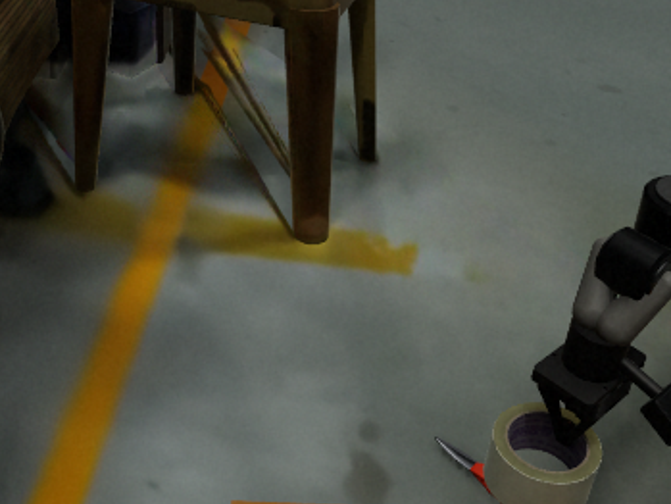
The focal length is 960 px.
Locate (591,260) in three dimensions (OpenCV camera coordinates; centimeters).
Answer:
(23.0, 0.8, 84.6)

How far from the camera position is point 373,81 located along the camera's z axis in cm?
169.3

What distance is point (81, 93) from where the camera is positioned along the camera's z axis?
1.512m

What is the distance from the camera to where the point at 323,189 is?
151.0 cm

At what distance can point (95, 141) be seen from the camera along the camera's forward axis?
1.567 m

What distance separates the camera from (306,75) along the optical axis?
140.4 cm

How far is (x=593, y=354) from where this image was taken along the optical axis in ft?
2.738

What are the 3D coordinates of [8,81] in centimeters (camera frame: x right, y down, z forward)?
(-47.9, -25.2, 148.3)

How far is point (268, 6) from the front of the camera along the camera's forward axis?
1.372 m

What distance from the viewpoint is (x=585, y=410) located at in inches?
32.78

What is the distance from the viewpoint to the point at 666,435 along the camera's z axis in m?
0.813
